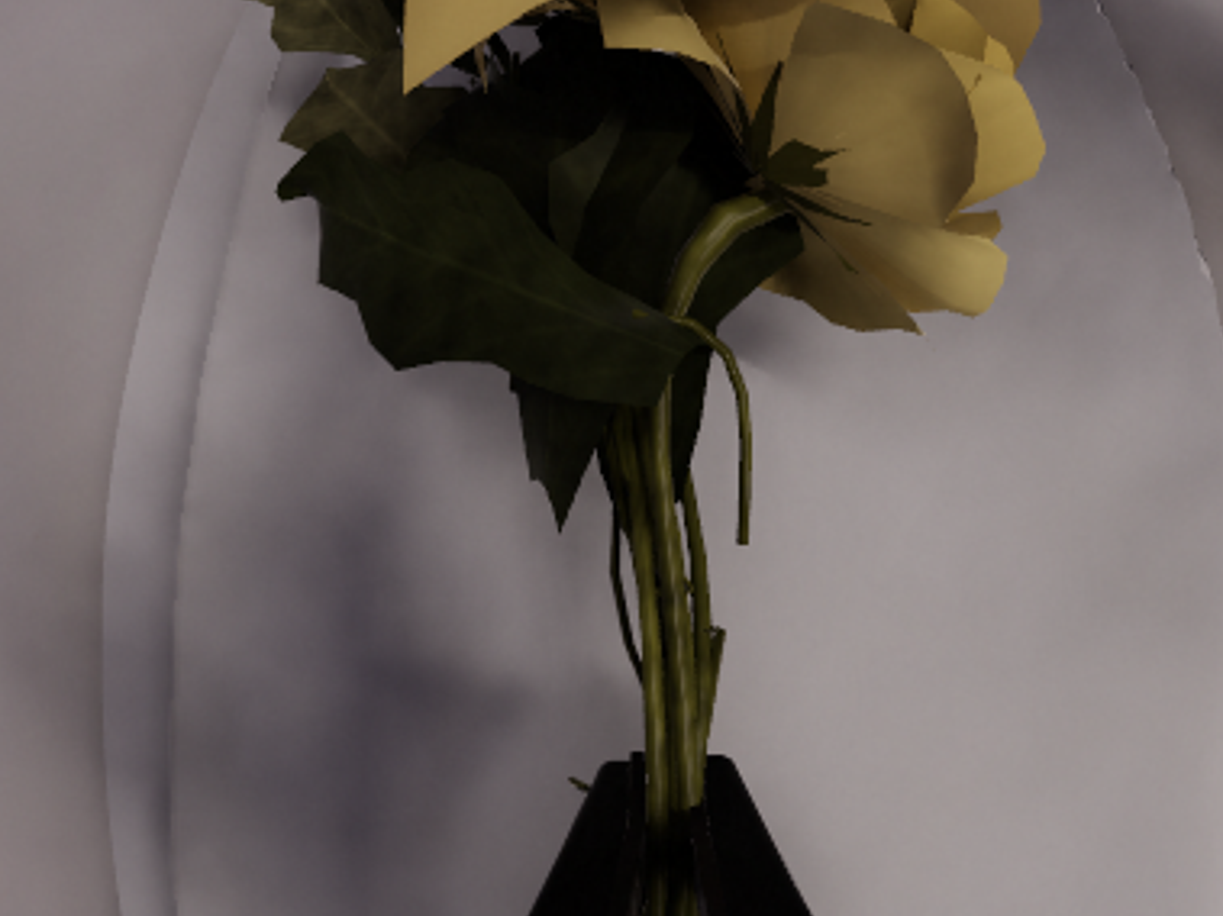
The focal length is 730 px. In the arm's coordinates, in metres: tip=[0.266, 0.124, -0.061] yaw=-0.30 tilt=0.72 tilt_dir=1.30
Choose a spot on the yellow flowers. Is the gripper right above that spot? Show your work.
Yellow flowers: at (808, 88)
Going straight down, the gripper lands at: (672, 750)
Gap right in the image: about 0.018 m
Gap up in the image: about 0.071 m
Image right, in the arm's axes = (cos(yaw), sin(yaw)) = (cos(-0.30), sin(-0.30)) = (0.955, -0.296)
Image up, in the arm's axes = (-sin(yaw), cos(yaw)) = (0.296, 0.955)
Move = gap right * image right + gap up * image up = 0.018 * (0.955, -0.296) + 0.071 * (0.296, 0.955) = (0.038, 0.062) m
Goal = tip + move = (0.266, 0.124) + (0.038, 0.062) = (0.304, 0.186) m
Distance to move = sqrt(0.038^2 + 0.062^2) = 0.073 m
Lined up (within 0.02 m)? 0.073 >= 0.02, so no
